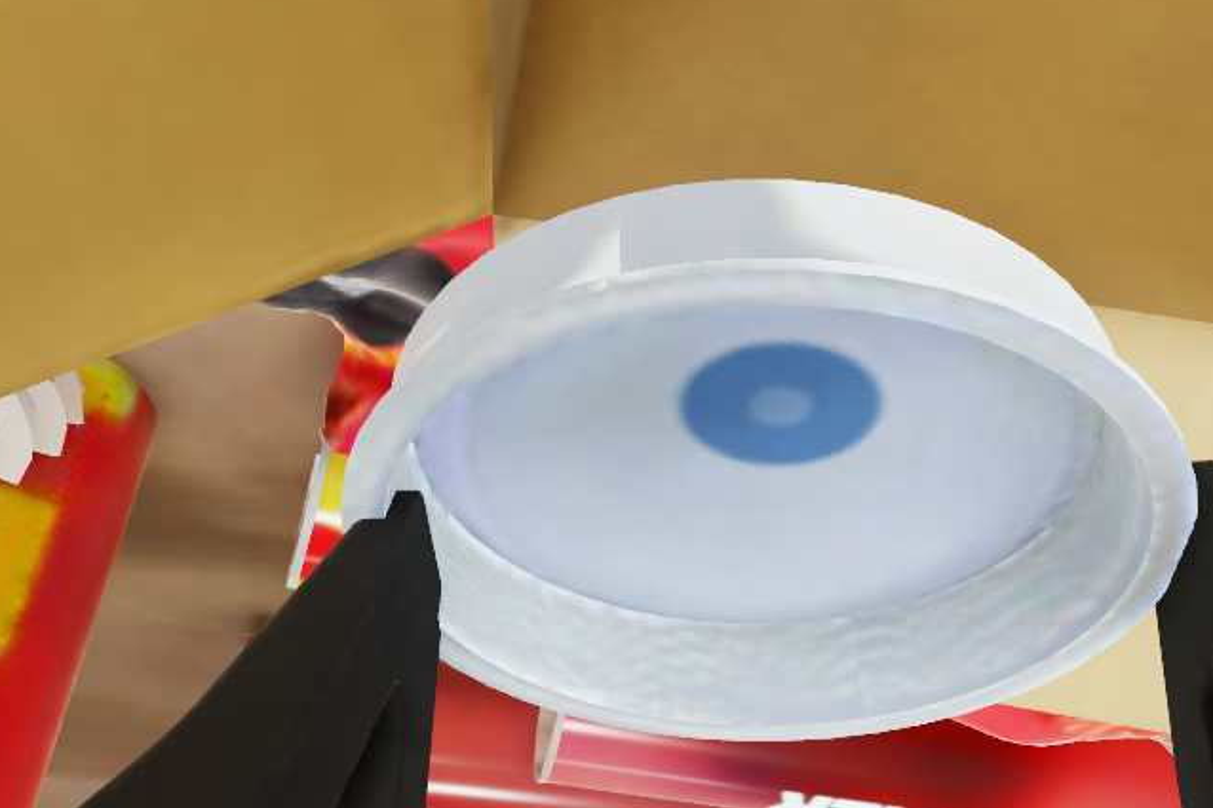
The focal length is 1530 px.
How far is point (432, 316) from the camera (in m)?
0.111
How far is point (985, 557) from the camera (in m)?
0.139
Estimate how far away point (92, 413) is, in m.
0.411
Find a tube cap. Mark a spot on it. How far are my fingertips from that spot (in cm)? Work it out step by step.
Where the fingertips would meet: pixel (798, 526), depth ≈ 12.4 cm
Tube cap: pixel (913, 535), depth ≈ 13.6 cm
Ahead = object depth - fingertip depth = 13.6 - 12.4 = 1.2 cm
Right of the fingertips ≈ 1.1 cm
Down from the fingertips ≈ 0.2 cm
Total distance = √(ahead² + right² + down²) = √(1.2² + 1.1² + 0.2²) = 1.6 cm
